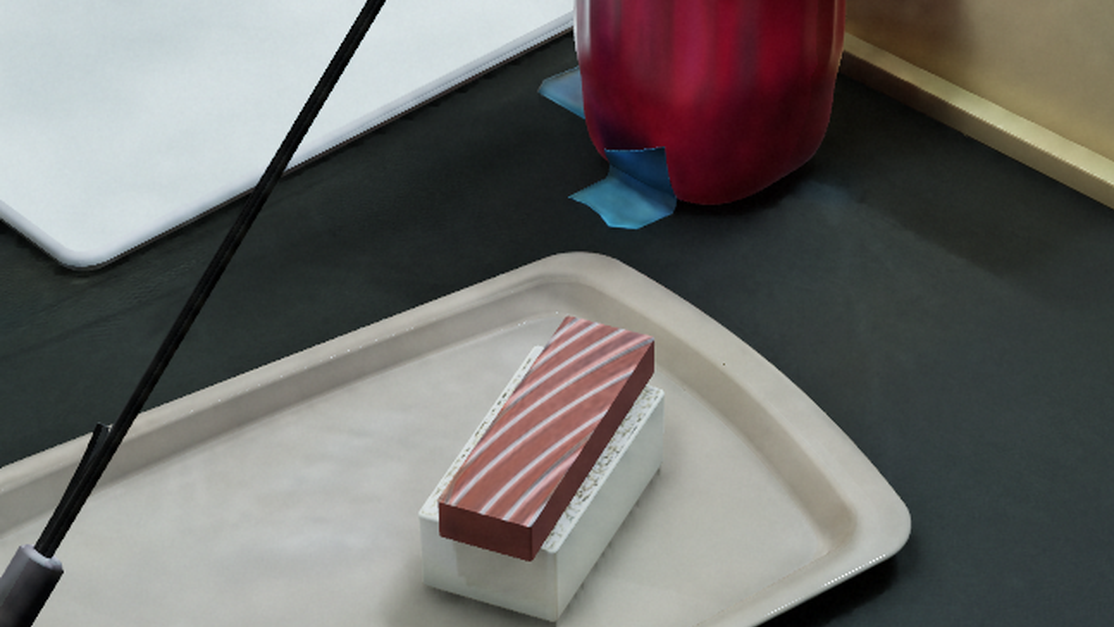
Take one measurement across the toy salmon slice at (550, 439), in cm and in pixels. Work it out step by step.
Actual size: about 2.6 cm
Endpoints: (502, 408), (592, 466)
Apparent size = sqrt((592 - 502)^2 + (466 - 408)^2) = 107 px
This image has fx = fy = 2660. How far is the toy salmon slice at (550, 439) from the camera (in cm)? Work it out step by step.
Depth = focal length * actual size / apparent size = 2660 * 2.6 / 107 = 64.6 cm
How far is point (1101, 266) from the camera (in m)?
0.747
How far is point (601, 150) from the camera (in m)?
0.772
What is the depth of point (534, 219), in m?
0.761
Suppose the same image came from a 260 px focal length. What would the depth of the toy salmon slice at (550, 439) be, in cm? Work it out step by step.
Depth = focal length * actual size / apparent size = 260 * 2.6 / 107 = 6.3 cm
